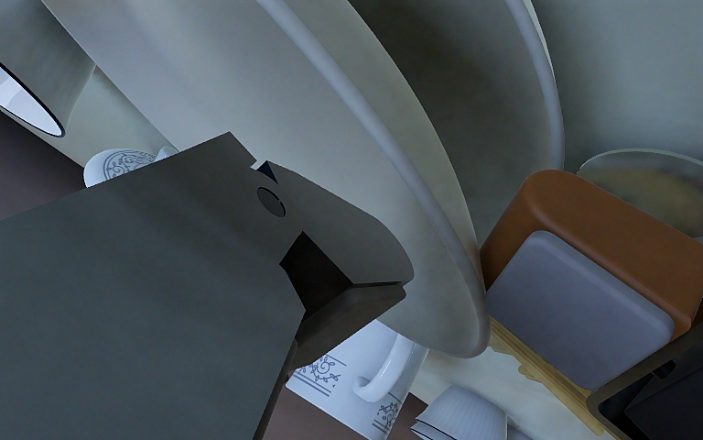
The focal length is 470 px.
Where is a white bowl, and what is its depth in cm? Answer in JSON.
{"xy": [469, 409], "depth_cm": 52.9}
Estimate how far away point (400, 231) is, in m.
0.161
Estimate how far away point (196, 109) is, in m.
0.218
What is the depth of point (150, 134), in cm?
36.6
